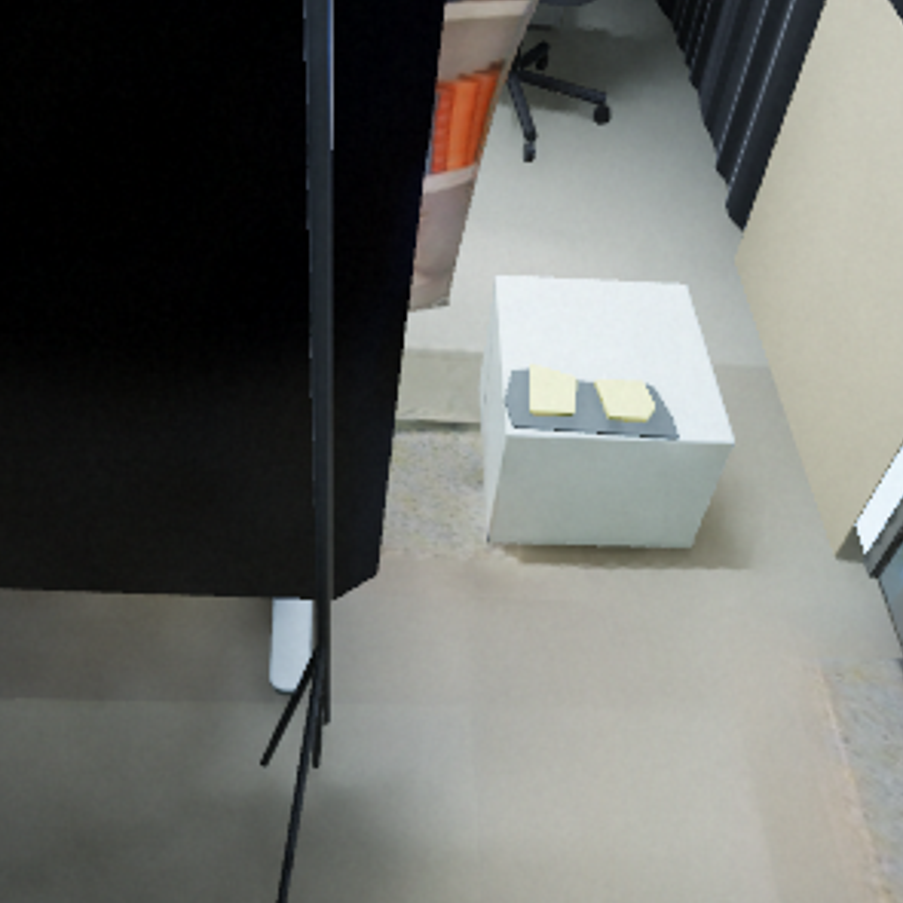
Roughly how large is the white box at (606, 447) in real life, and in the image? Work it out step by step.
True size ~ 57.7 cm
Edges: (604, 544), (610, 282)
Size in pixels = sqrt((610 - 604)**2 + (544 - 282)**2) = 262 px
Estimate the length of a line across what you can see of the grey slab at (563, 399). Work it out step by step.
True size ~ 31.9 cm
Edges: (505, 395), (667, 407)
Size in pixels = sqrt((667 - 505)**2 + (407 - 395)**2) = 162 px
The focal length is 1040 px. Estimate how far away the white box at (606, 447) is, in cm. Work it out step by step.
Depth = focal length * true size / size in pixels = 1040 * 57.7 / 262 = 229.0 cm
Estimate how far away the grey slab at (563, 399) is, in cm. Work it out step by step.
Depth = focal length * true size / size in pixels = 1040 * 31.9 / 162 = 204.8 cm
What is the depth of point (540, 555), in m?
2.194
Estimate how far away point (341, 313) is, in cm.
118.6
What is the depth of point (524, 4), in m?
1.031
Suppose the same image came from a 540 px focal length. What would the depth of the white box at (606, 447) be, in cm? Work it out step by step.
Depth = focal length * true size / size in pixels = 540 * 57.7 / 262 = 118.9 cm
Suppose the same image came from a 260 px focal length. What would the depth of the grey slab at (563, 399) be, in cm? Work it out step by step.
Depth = focal length * true size / size in pixels = 260 * 31.9 / 162 = 51.2 cm
